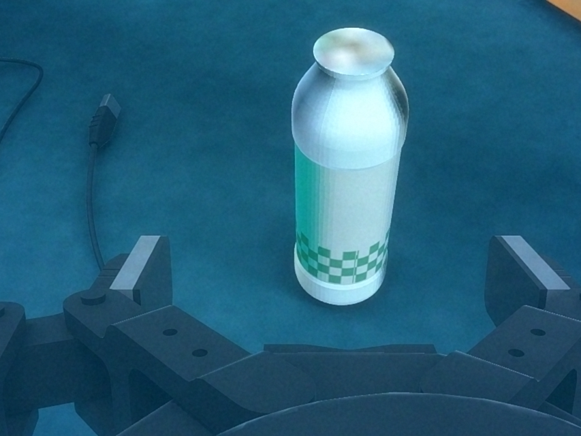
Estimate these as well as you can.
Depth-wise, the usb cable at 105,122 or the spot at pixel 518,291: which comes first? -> spot at pixel 518,291
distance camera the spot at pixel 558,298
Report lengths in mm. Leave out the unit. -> 138
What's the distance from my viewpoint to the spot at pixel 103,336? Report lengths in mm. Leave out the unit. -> 121
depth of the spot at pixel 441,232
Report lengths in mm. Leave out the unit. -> 307
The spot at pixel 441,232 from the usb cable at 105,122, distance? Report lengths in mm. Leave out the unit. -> 174
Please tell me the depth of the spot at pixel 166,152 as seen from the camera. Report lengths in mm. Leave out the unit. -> 343
